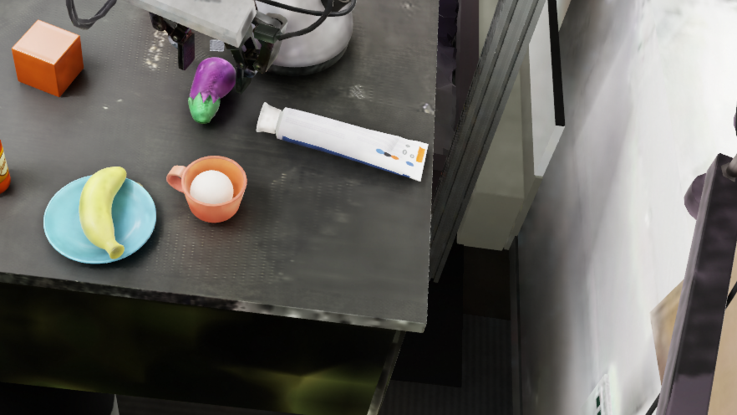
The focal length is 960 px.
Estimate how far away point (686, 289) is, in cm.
51.2
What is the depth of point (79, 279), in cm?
85.1
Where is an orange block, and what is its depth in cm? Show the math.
Location: (49, 54)
Edge pixels: (15, 45), (81, 71)
Apparent size = sqrt((81 - 15)**2 + (71 - 45)**2) = 71 px
Physical size ~ 7.1 cm
Distance = focal length * physical size / apparent size = 960 * 7.1 / 71 = 96.0 cm
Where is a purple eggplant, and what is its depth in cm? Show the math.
Location: (210, 75)
Edge pixels: (191, 113), (226, 60)
Apparent size = sqrt((226 - 191)**2 + (113 - 60)**2) = 64 px
Physical size ~ 6.8 cm
Distance = focal length * physical size / apparent size = 960 * 6.8 / 64 = 102.0 cm
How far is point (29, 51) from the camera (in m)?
0.936
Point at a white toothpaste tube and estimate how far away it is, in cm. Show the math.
Location: (304, 123)
Edge pixels: (277, 120), (424, 162)
Apparent size = sqrt((424 - 277)**2 + (162 - 120)**2) = 153 px
Physical size ~ 15.5 cm
Distance = focal length * physical size / apparent size = 960 * 15.5 / 153 = 97.3 cm
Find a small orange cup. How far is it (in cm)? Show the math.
Location: (232, 170)
Edge pixels: (193, 161), (235, 212)
Apparent size = sqrt((235 - 193)**2 + (212 - 161)**2) = 66 px
Physical size ~ 6.2 cm
Distance = focal length * physical size / apparent size = 960 * 6.2 / 66 = 90.2 cm
